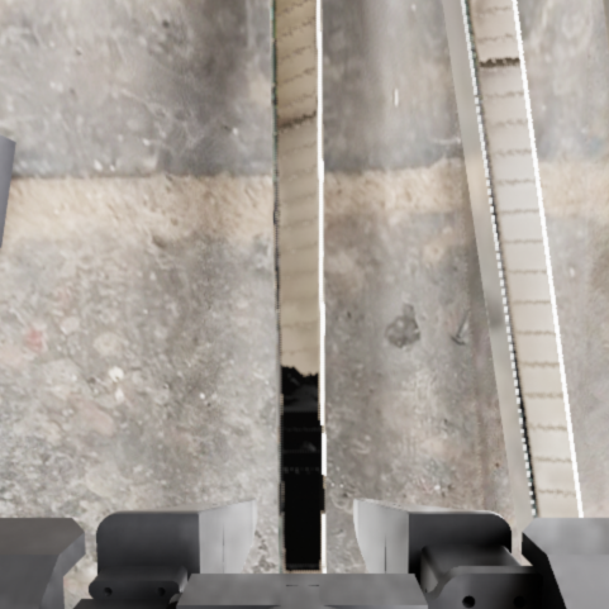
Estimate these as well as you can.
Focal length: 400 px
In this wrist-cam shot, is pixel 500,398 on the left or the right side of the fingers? right
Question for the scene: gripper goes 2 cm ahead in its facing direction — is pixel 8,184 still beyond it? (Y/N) Y
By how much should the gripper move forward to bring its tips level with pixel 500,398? ~0.8 cm
